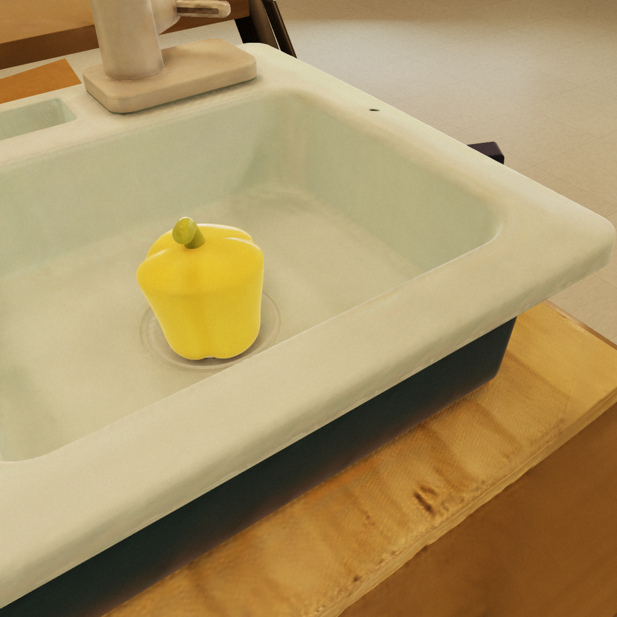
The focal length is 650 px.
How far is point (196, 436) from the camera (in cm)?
17.0
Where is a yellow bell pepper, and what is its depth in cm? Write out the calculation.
Pixel: (209, 310)
Endpoints: (194, 359), (203, 223)
Apparent size = sqrt((203 - 194)^2 + (359 - 223)^2) = 136 px
True size: about 5.6 cm
Depth = focal length * true size / apparent size = 650 * 5.6 / 136 = 26.8 cm
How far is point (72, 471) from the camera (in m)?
0.163
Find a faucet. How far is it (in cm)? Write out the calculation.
Pixel: (125, 91)
Endpoints: (101, 57), (254, 57)
Apparent size = 254 - 101 = 153 px
True size: about 8.0 cm
Depth = focal length * true size / apparent size = 650 * 8.0 / 153 = 34.0 cm
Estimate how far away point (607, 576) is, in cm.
23.7
